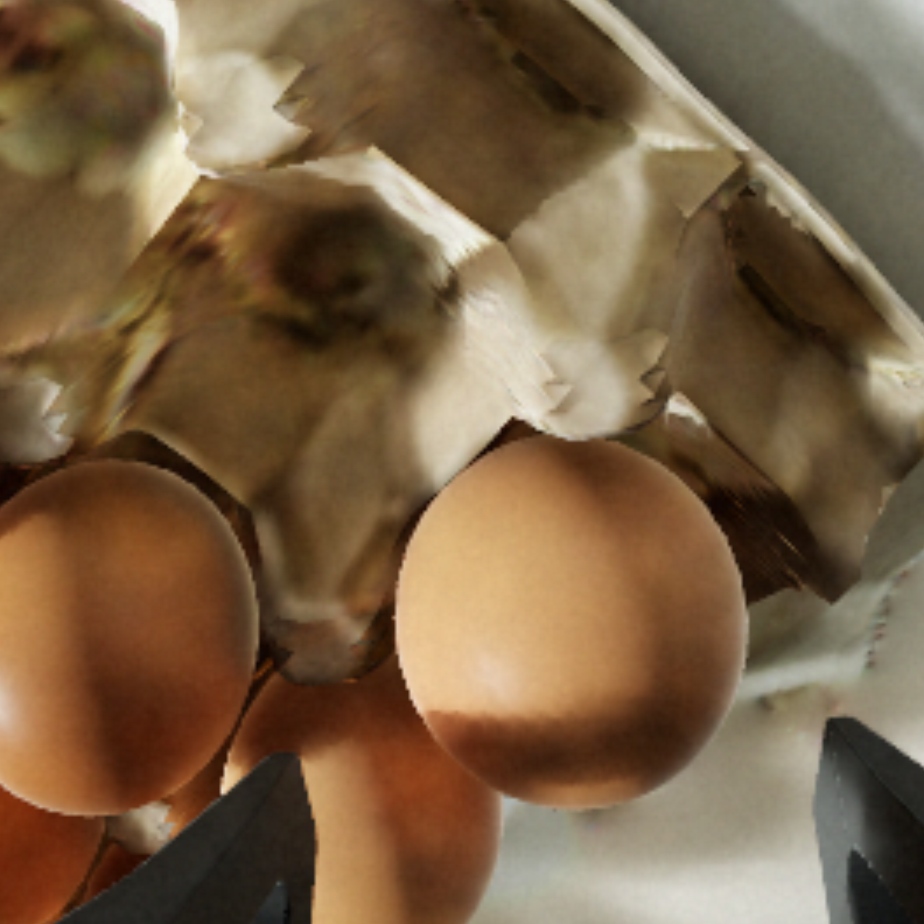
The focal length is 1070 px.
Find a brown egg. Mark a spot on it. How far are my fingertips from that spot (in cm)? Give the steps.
Where the fingertips would meet: at (561, 783), depth ≈ 11.6 cm
Brown egg: at (537, 628), depth ≈ 11.1 cm
Ahead = object depth − fingertip depth = 11.1 − 11.6 = -0.5 cm
Right of the fingertips ≈ -0.3 cm
Down from the fingertips ≈ -1.8 cm
Total distance = √(ahead² + right² + down²) = √((-0.5)² + (-0.3)² + (-1.8)²) = 1.9 cm
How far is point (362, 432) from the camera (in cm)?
14.7
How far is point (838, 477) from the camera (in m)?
0.141
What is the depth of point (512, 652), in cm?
11.1
